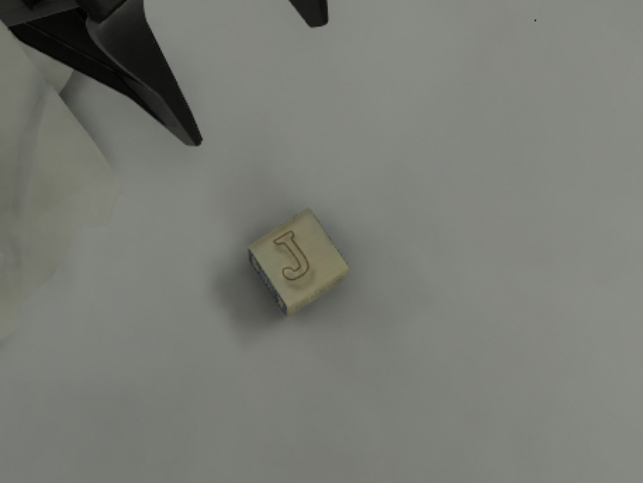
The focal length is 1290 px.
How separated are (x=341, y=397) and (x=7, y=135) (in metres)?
0.175

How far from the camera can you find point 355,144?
0.541 meters

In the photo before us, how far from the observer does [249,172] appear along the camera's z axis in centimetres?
53.7

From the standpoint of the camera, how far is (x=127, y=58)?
390mm

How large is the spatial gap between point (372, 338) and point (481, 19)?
0.145 metres

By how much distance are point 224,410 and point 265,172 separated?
99 mm

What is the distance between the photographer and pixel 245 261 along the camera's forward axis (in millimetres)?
530

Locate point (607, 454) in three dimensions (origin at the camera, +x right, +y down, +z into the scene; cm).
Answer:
(11.2, 8.3, 52.4)

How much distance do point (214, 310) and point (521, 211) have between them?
0.133 m

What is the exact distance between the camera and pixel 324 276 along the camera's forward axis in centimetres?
50.1

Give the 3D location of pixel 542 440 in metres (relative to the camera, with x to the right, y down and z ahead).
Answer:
(0.087, 0.078, 0.523)

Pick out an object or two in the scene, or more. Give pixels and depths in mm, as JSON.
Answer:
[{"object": "small letter block", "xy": [301, 259], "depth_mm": 501}]

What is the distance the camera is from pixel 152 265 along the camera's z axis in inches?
20.80

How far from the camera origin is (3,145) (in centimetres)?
53.1

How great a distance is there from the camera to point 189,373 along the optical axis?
52.1 cm
